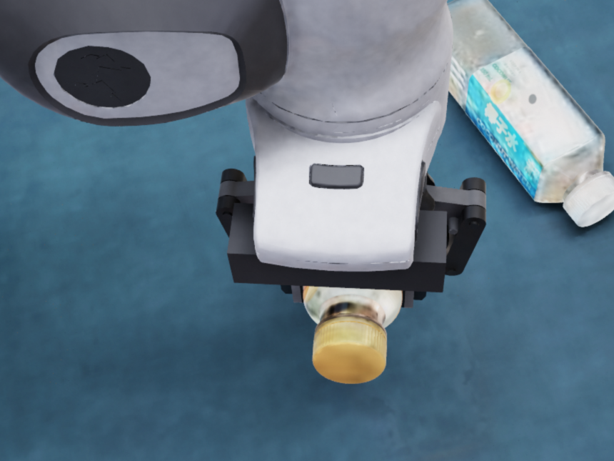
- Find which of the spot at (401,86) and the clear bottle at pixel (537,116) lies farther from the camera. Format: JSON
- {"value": "clear bottle at pixel (537,116)"}
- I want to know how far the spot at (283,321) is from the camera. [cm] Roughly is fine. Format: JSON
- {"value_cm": 72}
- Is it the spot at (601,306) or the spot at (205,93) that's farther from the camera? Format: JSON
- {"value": "spot at (601,306)"}
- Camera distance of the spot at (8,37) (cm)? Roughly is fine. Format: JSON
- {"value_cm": 34}
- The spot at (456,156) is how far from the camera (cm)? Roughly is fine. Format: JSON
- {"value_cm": 78}
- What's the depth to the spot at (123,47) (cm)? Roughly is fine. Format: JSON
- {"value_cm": 34}
